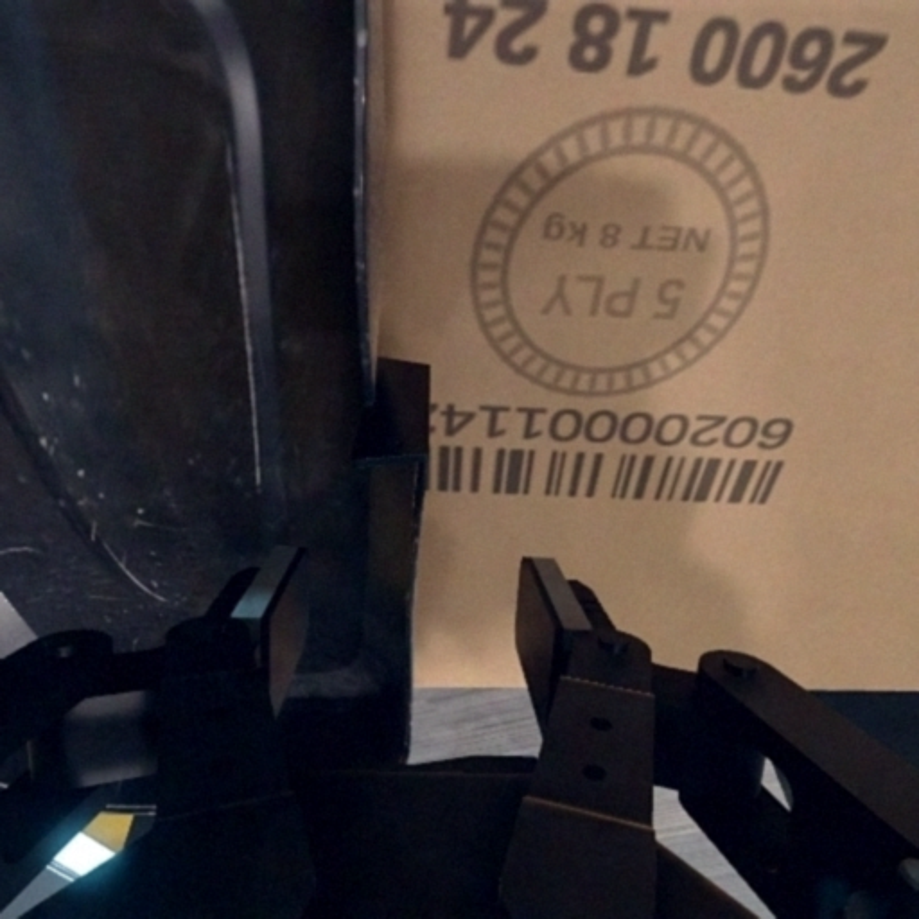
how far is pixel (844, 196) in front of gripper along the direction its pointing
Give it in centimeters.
1.8 cm
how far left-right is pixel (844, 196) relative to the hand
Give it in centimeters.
right by 9.6 cm
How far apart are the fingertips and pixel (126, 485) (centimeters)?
9.4 cm
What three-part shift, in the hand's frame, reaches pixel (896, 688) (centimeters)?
right by 18.9 cm, down by 8.7 cm, forward by 9.7 cm
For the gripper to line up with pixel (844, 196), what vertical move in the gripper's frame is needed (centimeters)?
up by 8.6 cm
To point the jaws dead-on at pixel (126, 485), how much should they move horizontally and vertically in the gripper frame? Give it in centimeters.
left by 7.9 cm, up by 1.4 cm
